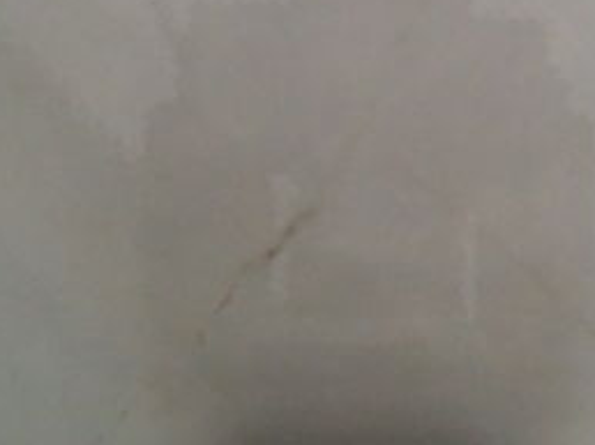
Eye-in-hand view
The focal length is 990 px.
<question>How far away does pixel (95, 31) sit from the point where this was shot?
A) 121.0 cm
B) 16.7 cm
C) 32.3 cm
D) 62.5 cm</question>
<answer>B) 16.7 cm</answer>
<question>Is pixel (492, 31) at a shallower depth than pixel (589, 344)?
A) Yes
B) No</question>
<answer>A) Yes</answer>
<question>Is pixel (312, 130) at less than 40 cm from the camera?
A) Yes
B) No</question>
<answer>A) Yes</answer>
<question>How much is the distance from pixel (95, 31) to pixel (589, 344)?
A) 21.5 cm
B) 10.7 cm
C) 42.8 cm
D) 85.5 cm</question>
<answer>B) 10.7 cm</answer>
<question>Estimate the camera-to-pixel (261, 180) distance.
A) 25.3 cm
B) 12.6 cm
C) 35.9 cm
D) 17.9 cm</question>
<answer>D) 17.9 cm</answer>
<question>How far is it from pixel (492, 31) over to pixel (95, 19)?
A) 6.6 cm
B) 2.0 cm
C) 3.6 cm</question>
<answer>A) 6.6 cm</answer>
